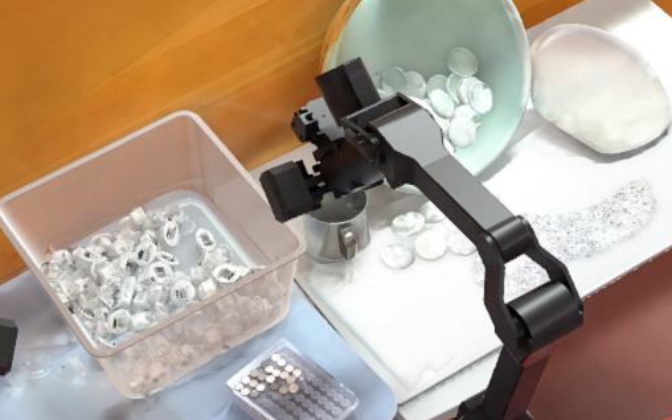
* **the battery tray seen at x=323, y=402 to point x=562, y=155 dist:** 0.60 m
* **point x=458, y=4 camera depth:** 2.50 m
* **range point x=212, y=291 to point x=314, y=390:** 0.20 m
* **shallower of point x=562, y=155 and the battery tray seen at x=323, y=402:** the battery tray seen at x=323, y=402
